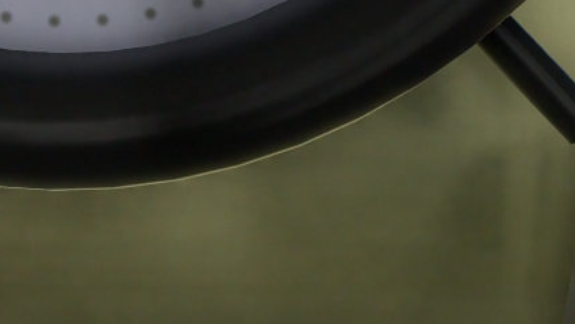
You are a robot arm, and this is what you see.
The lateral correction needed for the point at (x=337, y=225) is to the right.
